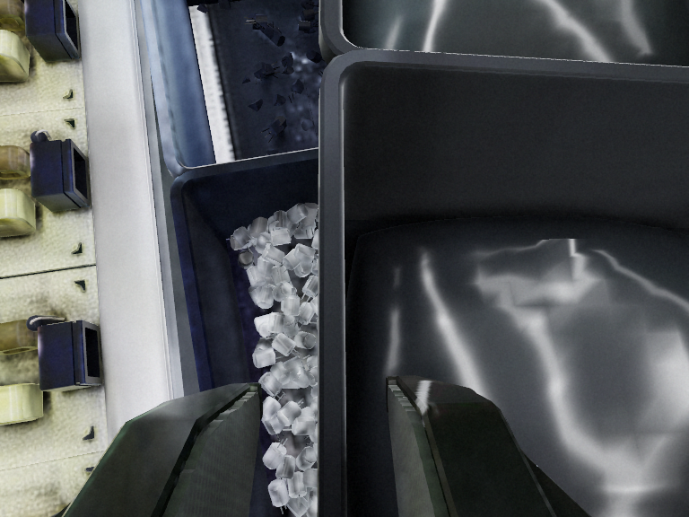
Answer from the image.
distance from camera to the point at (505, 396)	4.1 inches
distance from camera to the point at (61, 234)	7.6 inches
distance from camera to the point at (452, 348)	4.3 inches
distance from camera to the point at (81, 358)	6.6 inches
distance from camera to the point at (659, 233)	5.2 inches
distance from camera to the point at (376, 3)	5.4 inches
